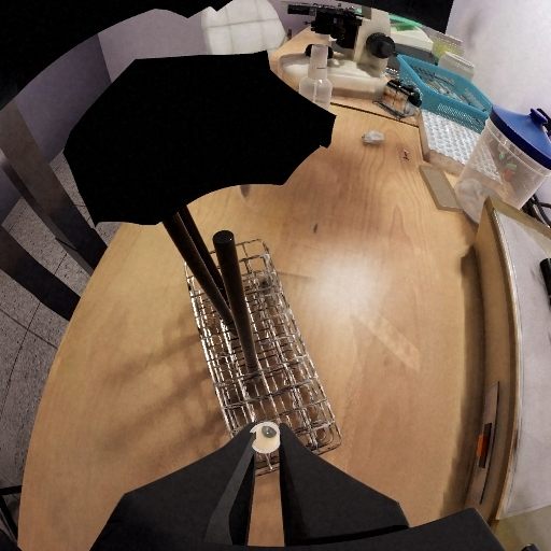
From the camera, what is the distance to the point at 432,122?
39.1 cm

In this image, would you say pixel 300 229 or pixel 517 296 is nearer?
pixel 517 296

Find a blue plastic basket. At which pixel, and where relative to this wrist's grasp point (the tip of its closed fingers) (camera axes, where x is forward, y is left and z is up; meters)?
(435, 98), offset (0.274, -0.306, 0.404)

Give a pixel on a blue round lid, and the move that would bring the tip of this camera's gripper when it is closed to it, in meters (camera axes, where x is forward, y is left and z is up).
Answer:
[538,144], offset (0.066, -0.286, 0.209)

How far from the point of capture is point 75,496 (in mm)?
140

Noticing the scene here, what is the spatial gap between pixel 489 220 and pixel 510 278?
77 mm

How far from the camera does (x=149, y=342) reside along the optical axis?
0.219m

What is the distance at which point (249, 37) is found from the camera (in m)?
0.725

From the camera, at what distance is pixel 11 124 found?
160 millimetres

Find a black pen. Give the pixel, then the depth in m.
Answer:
[232,270], 0.101 m

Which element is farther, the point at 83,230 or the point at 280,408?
the point at 83,230

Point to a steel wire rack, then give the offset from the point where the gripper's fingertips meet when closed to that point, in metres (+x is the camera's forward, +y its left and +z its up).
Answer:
(311,365), offset (0.056, -0.026, 0.013)

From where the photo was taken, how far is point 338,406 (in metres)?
0.198

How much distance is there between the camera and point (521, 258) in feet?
0.578

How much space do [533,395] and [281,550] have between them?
0.212 meters

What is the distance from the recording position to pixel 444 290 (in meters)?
0.251

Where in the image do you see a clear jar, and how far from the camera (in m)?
(491, 161), 0.231 m

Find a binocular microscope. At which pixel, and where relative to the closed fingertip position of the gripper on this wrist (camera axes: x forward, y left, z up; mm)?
(359,44), offset (283, -171, 528)

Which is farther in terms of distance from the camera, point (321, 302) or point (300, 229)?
point (300, 229)

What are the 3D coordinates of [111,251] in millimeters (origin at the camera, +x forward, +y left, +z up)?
(265, 182, 27)

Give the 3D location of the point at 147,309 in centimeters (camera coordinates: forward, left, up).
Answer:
(23.4, 11.9, -3.2)

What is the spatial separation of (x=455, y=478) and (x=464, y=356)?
0.391 ft

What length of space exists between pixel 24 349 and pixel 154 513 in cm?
185.7
